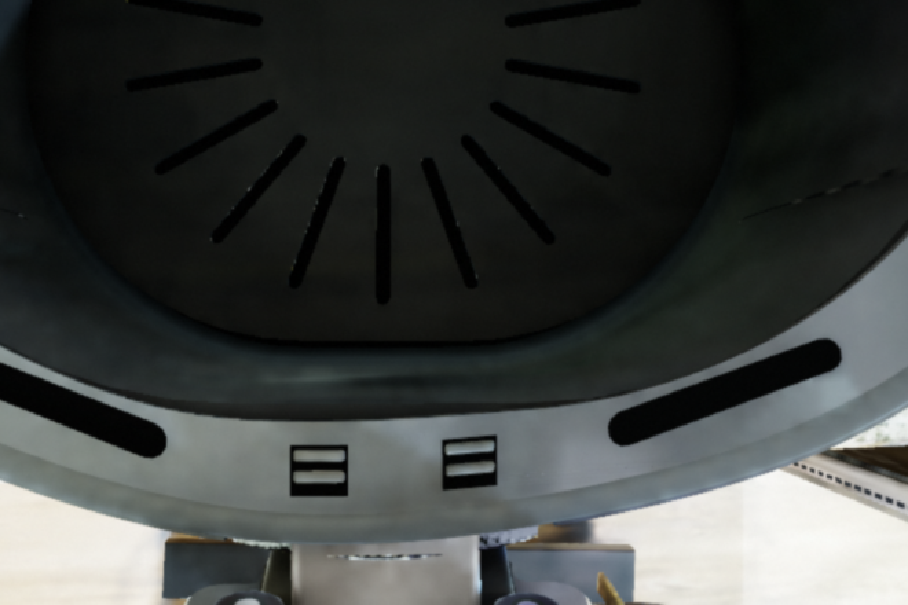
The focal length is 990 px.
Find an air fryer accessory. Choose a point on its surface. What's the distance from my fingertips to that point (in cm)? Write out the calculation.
Where the fingertips would meet: at (388, 545), depth ≈ 19.6 cm
Air fryer accessory: at (387, 83), depth ≈ 28.3 cm
Ahead = object depth - fingertip depth = 28.3 - 19.6 = 8.7 cm
Right of the fingertips ≈ -0.1 cm
Down from the fingertips ≈ -10.8 cm
Straight-line distance = √(ahead² + right² + down²) = √(8.7² + (-0.1)² + (-10.8)²) = 13.9 cm
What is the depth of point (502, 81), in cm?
28.3
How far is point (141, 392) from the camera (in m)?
0.16
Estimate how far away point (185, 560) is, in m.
1.32
